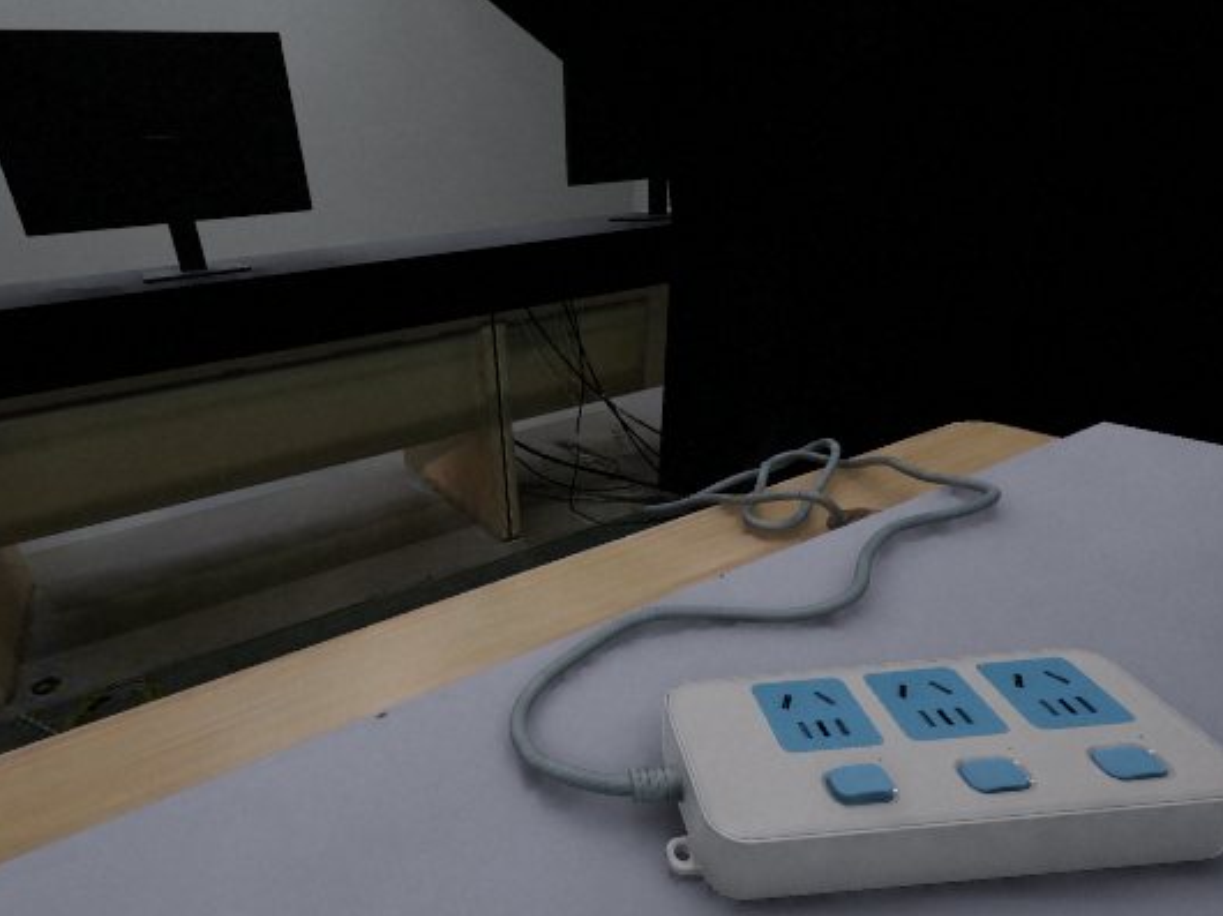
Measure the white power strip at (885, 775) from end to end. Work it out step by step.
Real span ≈ 18.4 cm
Endpoints: (630, 798), (1220, 746)
Apparent span = sqrt((1220 - 630)^2 + (798 - 746)^2) = 592 px
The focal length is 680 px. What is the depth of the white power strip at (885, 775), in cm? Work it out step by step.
Depth = focal length * real span / apparent span = 680 * 18.4 / 592 = 21.1 cm
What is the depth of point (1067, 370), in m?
1.207
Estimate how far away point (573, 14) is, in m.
1.233
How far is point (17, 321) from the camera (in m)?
1.121
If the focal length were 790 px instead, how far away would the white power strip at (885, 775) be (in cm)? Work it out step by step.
Depth = focal length * real span / apparent span = 790 * 18.4 / 592 = 24.6 cm
